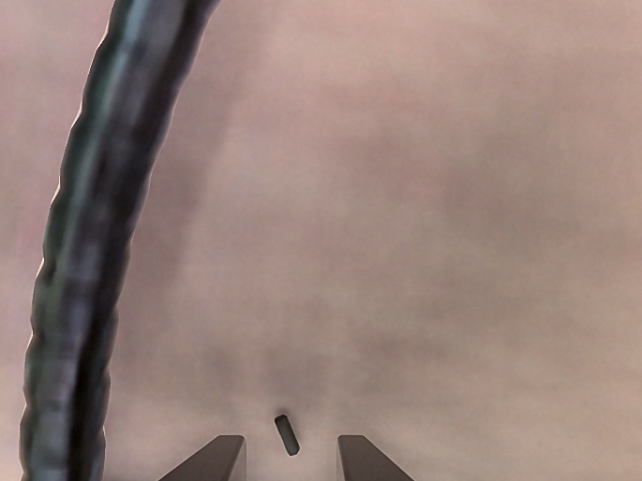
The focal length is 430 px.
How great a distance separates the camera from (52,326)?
5.9 centimetres

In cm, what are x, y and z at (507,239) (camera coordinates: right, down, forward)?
(3.2, 0.0, 7.4)

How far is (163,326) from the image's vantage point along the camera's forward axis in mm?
74

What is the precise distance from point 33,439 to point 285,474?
42 mm

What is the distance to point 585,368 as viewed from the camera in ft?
0.253

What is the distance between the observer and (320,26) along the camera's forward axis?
68 mm

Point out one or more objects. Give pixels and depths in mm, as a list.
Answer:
- black wire harness [149, 80]: 55 mm

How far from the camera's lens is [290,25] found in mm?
68

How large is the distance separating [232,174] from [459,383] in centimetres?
5.4

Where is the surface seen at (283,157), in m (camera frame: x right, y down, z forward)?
(-0.006, -0.014, 0.071)

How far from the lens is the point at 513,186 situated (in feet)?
0.237

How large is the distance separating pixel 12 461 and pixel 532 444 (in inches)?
3.74

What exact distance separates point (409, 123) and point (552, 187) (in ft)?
0.086

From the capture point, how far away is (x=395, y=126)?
0.231 ft

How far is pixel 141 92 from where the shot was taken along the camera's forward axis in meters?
0.055
